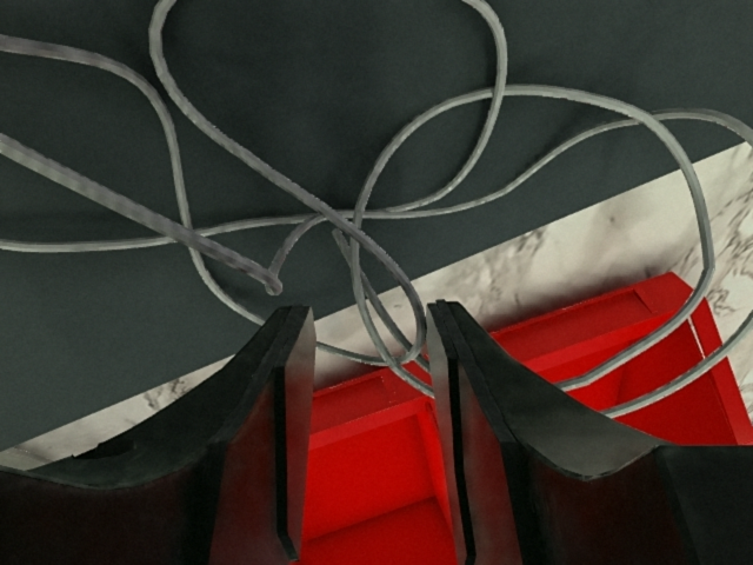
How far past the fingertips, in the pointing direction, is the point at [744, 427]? 27 mm.
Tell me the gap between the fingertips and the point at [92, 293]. 74 mm, roughly.
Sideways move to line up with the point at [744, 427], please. Just about 163 mm right.
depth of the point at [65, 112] I'd say 131 mm.
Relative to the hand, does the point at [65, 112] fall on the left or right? For the point at [65, 112], it's left.
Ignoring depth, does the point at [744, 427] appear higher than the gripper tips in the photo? No.
